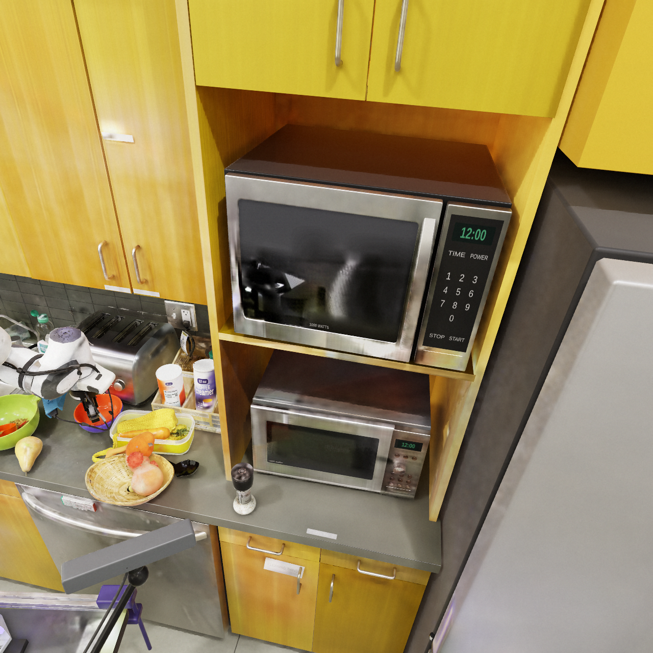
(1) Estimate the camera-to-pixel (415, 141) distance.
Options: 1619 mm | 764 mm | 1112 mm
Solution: 1112 mm
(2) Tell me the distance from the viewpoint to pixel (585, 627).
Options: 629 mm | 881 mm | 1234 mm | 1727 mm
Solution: 881 mm
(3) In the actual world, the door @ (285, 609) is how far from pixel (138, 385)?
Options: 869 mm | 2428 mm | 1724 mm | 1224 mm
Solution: 869 mm
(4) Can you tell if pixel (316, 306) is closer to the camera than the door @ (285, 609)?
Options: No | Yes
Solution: Yes
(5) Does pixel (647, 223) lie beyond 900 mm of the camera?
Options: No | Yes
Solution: No
